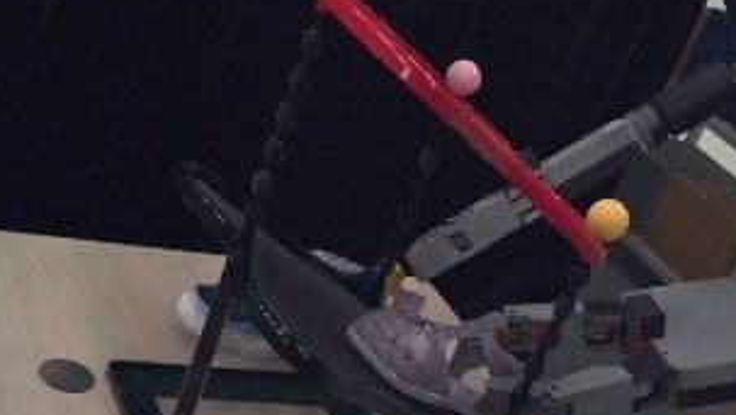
camera depth of the cable grommet seen at [54, 377]: 3.6 feet
camera depth of the purple sandal seen at [421, 348]: 3.3 feet
camera depth of the spot at pixel [601, 163]: 4.2 feet
